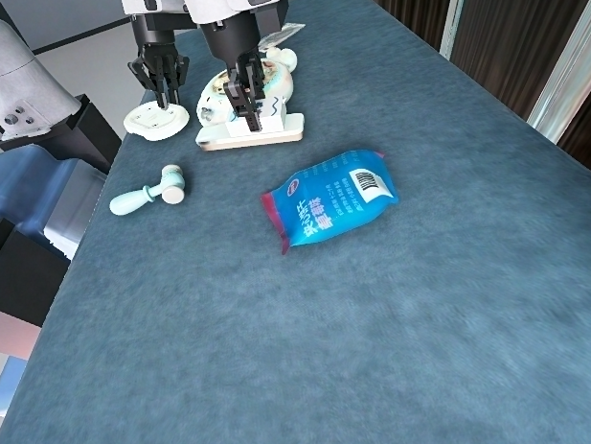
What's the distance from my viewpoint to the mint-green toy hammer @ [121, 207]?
~43.8 cm
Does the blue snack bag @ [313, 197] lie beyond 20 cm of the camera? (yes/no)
yes
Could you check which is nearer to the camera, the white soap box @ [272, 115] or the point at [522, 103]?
the white soap box @ [272, 115]
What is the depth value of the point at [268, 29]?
~33.5 cm
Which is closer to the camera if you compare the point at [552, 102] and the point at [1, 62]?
the point at [552, 102]
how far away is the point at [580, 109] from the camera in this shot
~43.7 cm
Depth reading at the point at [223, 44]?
~35.9 cm
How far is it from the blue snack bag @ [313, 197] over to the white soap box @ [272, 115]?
~18.4 cm
